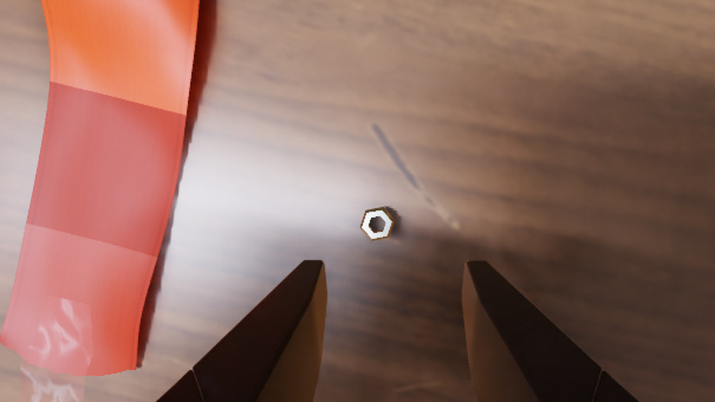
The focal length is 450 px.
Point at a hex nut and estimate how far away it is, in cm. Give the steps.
Pixel: (368, 213)
Edge pixels: (371, 241), (382, 206)
Size in the image = sqrt((382 - 371)^2 + (241 - 206)^2) = 37 px
Real size ≈ 1.0 cm
Depth = focal length * real size / size in the image = 450 * 1.0 / 37 = 12.2 cm
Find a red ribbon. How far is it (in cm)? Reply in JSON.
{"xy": [132, 159], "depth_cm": 12.9}
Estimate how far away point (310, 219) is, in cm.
13.1
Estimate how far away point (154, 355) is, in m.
0.134
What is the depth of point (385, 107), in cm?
12.8
